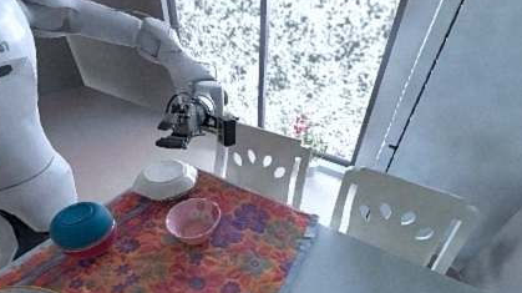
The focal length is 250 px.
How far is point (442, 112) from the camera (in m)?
1.000
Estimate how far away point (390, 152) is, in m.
1.188
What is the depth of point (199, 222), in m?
0.732
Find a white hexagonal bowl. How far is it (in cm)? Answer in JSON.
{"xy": [155, 176], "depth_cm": 78.1}
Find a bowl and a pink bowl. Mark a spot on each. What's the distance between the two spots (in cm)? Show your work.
Bowl: at (82, 232), depth: about 55.9 cm
Pink bowl: at (204, 216), depth: about 73.8 cm
Gap across the image: about 22.1 cm
Depth gap = 73.8 - 55.9 = 17.9 cm
Distance = sqrt(gap across the image^2 + depth gap^2) = sqrt(22.1^2 + 17.9^2) = 28.4 cm
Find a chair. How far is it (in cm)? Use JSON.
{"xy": [419, 201], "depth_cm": 72.6}
